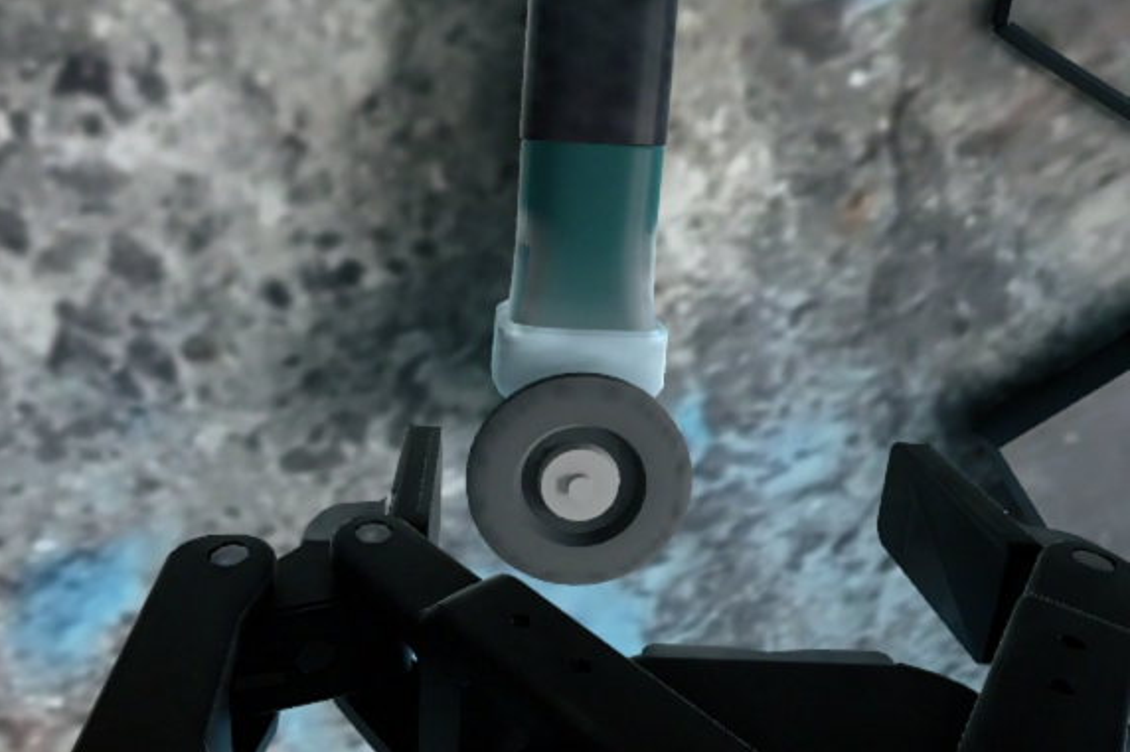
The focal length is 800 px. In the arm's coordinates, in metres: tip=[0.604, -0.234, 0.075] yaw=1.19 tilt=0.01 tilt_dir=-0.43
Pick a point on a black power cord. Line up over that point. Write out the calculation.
Black power cord: at (1063, 68)
Going straight down, the gripper lands at: (591, 294)
Offset right in the picture ≈ 0.180 m
Offset up in the picture ≈ 0.086 m
Picture right, in the arm's axes = (cos(yaw), sin(yaw)) = (cos(1.19), sin(1.19)) = (0.372, 0.928)
Picture up, in the arm's axes = (-sin(yaw), cos(yaw)) = (-0.928, 0.372)
Move = offset right × picture right + offset up × picture up = 0.180 × (0.372, 0.928) + 0.086 × (-0.928, 0.372) = (-0.013, 0.199) m
New position = tip + move = (0.604, -0.234) + (-0.013, 0.199) = (0.591, -0.035) m
Distance to move = √((-0.013)² + 0.199²) = 0.199 m
Lined up already (within 0.02 m)? 0.199 ≥ 0.02, so no
